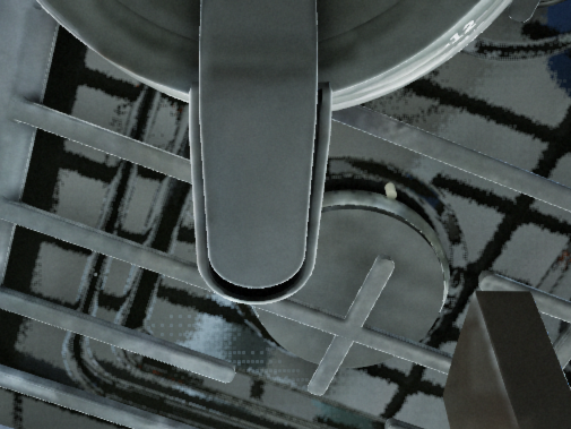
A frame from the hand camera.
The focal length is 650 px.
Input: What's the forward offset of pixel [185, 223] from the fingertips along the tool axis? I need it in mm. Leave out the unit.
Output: 222
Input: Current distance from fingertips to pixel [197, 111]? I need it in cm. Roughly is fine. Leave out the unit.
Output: 5
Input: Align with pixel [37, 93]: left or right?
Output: left
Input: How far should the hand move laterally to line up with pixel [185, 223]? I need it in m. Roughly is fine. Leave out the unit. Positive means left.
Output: 0.04
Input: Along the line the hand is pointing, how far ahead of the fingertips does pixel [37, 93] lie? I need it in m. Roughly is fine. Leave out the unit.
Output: 0.19
